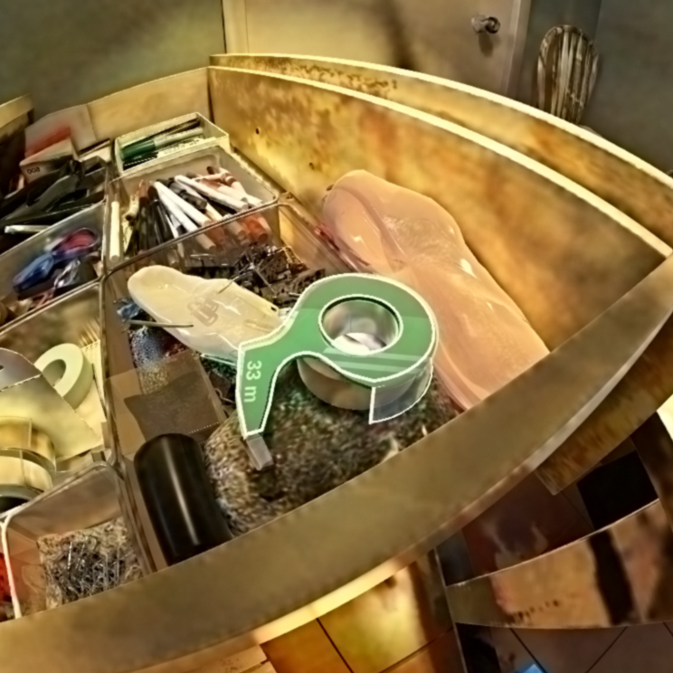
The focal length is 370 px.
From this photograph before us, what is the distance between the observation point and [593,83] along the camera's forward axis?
3.136ft

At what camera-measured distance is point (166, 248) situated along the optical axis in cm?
23.9

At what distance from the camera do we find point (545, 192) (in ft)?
0.420

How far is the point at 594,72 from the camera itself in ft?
3.013

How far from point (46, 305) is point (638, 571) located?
0.450 m

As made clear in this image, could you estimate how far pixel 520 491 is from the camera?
836 mm

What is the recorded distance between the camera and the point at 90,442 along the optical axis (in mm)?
180

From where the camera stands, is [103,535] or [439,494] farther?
[103,535]

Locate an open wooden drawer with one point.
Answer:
(600,280)

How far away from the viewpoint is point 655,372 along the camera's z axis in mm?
116

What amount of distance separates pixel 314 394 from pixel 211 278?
140 millimetres

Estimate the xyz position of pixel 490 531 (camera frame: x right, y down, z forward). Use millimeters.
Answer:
(382, 488, 773)

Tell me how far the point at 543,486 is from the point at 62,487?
3.452 feet

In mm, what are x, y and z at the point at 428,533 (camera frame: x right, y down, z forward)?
(12, 26, 43)

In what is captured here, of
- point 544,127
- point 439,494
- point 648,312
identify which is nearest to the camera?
point 439,494

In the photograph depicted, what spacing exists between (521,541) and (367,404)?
0.903 meters

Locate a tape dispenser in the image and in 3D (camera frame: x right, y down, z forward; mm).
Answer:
(406, 346), at (25, 4, 131)

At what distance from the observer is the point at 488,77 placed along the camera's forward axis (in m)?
0.883

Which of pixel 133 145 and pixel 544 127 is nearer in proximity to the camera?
pixel 544 127

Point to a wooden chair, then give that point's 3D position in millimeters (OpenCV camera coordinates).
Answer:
[563, 74], at (761, -915, 864)
